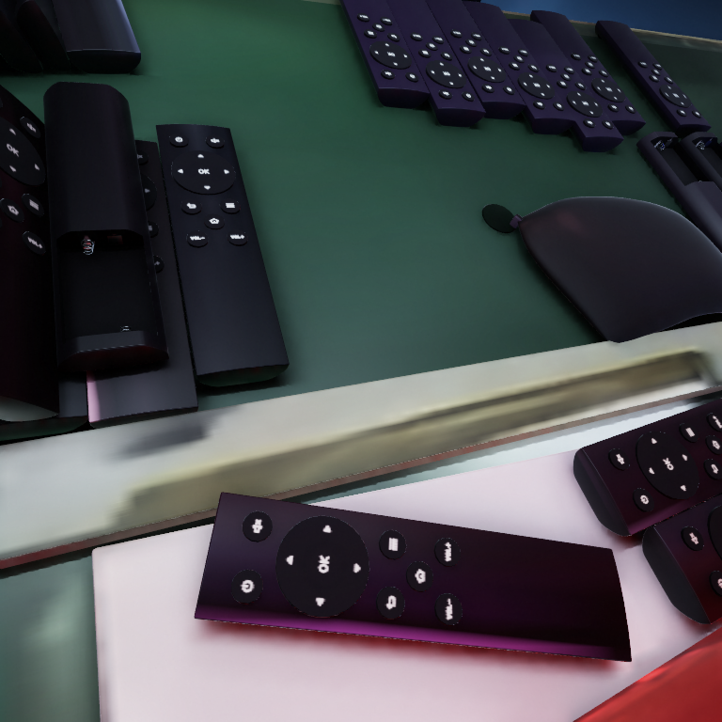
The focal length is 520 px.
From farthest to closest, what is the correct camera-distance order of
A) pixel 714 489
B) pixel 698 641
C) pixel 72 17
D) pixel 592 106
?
pixel 592 106
pixel 72 17
pixel 714 489
pixel 698 641

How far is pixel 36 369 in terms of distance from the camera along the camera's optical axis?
19.8 cm

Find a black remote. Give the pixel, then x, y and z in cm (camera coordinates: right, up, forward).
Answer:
[92, 199], at (-12.5, 7.5, 24.1)

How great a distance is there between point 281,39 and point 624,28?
0.394 m

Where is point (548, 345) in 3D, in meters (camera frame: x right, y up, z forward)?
(0.115, 0.010, 0.318)

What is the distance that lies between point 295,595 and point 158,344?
11.5cm

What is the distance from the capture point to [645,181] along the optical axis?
445 mm

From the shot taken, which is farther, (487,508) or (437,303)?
(437,303)

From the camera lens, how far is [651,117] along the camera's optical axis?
1.664 ft

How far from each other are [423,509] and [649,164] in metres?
0.407

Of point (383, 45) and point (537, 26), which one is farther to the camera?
point (537, 26)

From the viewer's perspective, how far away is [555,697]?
0.664 feet

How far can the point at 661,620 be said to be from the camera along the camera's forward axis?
0.230 m

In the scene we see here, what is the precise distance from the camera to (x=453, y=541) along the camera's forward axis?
204mm

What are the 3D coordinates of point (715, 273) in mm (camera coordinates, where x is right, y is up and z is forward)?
(252, 62, 368)

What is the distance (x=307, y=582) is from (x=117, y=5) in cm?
38.5

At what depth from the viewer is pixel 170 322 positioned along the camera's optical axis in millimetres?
239

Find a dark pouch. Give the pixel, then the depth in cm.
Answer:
[623, 289], 33.1 cm

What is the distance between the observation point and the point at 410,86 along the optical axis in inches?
15.41
